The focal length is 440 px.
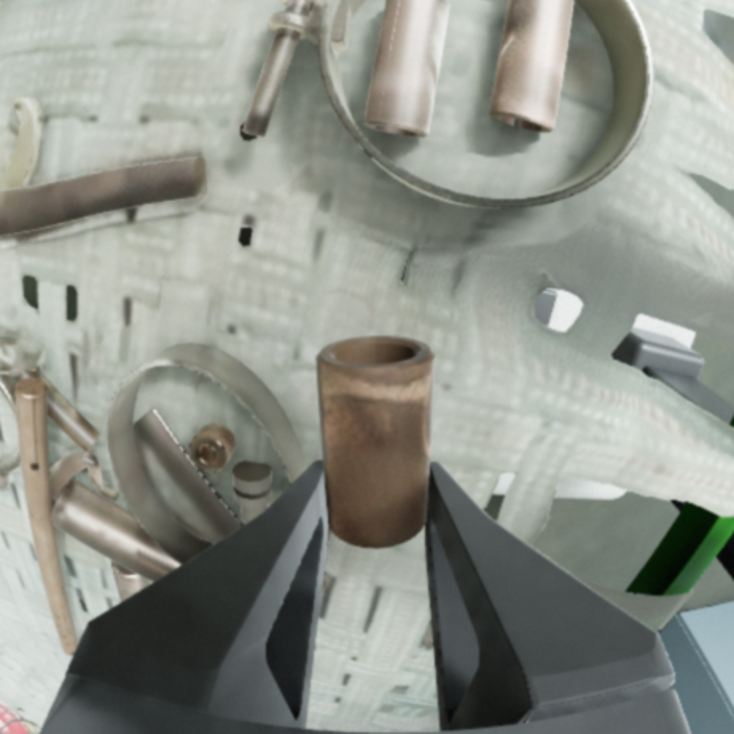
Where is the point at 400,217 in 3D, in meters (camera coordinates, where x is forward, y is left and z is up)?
(0.184, -0.014, 0.066)

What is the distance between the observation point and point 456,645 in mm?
81

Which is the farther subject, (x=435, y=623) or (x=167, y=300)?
(x=167, y=300)

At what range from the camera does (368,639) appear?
0.289 meters

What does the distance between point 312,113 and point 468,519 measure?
0.179 m

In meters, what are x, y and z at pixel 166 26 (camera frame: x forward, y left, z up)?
(0.152, 0.099, 0.164)

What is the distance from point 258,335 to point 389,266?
0.072m

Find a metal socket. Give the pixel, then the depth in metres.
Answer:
[408,7], 0.131 metres

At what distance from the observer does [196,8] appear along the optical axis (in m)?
0.149

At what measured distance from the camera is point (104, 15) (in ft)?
0.479

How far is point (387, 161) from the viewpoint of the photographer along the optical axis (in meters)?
0.147

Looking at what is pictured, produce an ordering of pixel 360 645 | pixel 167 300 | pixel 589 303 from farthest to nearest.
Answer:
pixel 360 645 > pixel 167 300 > pixel 589 303

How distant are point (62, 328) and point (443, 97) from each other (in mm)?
235

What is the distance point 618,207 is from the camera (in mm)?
173

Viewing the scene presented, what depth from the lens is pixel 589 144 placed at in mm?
163

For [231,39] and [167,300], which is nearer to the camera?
[231,39]

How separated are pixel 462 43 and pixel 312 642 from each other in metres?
0.220

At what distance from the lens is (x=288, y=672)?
77 mm
